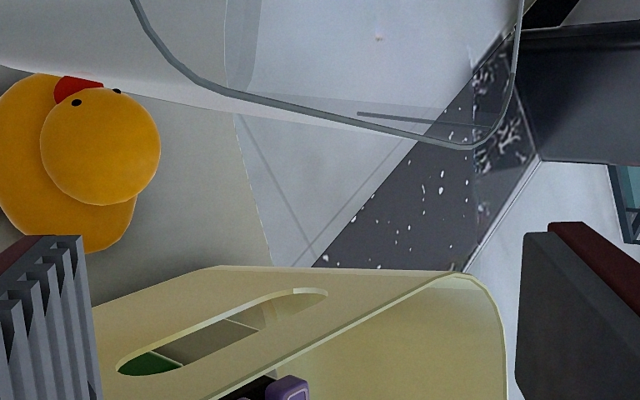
The point at column 337, row 390 lies roughly 19 cm from the fingertips.
The lateral correction needed for the point at column 181, row 327 is to the left.
Straight-line range from the fingertips to the point at column 282, row 278: 13 cm.
The approach-axis offset between the TCP and the point at column 181, row 327 is 9 cm.
